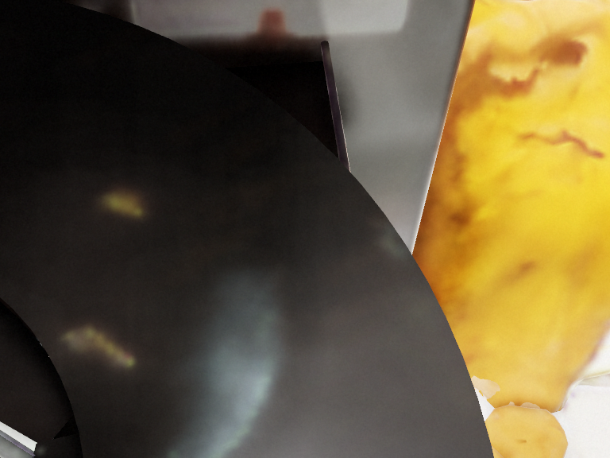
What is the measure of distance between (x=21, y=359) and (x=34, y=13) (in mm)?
64

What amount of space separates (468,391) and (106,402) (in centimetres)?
5.1

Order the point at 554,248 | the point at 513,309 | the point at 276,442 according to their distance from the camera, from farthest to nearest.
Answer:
the point at 513,309 > the point at 554,248 > the point at 276,442

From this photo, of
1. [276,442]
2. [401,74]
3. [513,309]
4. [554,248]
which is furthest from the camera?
[513,309]

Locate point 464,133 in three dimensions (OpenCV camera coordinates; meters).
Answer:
(0.073, -0.044, 0.412)

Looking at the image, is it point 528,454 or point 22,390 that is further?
point 528,454

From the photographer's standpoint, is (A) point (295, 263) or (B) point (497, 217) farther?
(B) point (497, 217)

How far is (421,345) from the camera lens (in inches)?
5.11

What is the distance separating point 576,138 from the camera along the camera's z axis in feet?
1.263

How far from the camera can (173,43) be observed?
0.523 feet

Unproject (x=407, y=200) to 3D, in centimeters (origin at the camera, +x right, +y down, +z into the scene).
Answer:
(3.1, -0.9, 27.6)

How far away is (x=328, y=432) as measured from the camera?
123 millimetres

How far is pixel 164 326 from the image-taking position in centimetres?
13.1

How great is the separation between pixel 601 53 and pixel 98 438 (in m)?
0.338

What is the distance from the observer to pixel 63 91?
0.503 ft

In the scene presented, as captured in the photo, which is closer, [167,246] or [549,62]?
[167,246]

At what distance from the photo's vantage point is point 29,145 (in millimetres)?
147

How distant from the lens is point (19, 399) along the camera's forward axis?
0.137m

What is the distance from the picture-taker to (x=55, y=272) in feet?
0.444

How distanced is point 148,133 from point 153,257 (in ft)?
0.078

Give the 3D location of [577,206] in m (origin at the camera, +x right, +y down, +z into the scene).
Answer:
(0.113, -0.009, 0.374)

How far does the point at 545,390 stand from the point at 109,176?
0.329m
